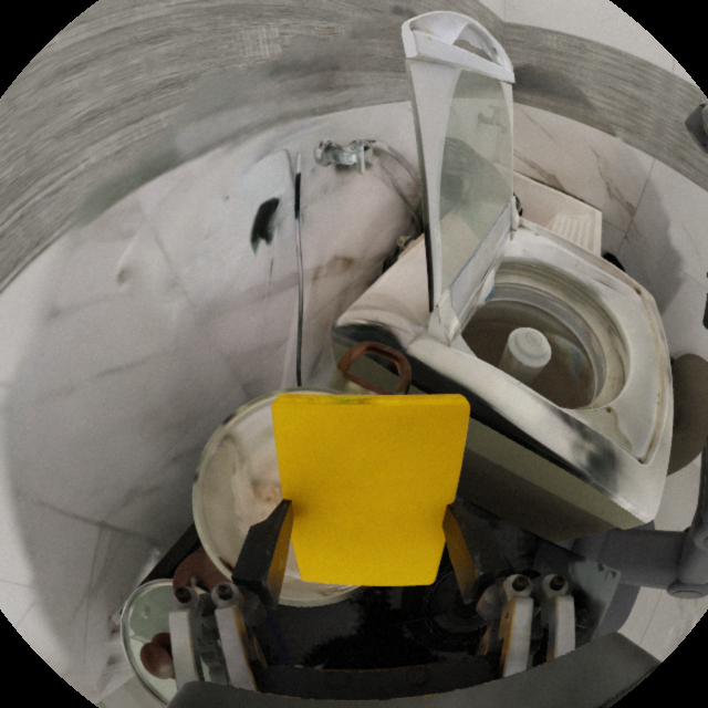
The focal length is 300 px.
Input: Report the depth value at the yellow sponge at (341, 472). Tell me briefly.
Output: About 11.5 centimetres.
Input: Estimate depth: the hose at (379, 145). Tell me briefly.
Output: Somewhere near 39.0 centimetres.
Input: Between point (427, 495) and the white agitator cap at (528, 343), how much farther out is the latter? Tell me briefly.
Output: Around 40.6 centimetres, I think.
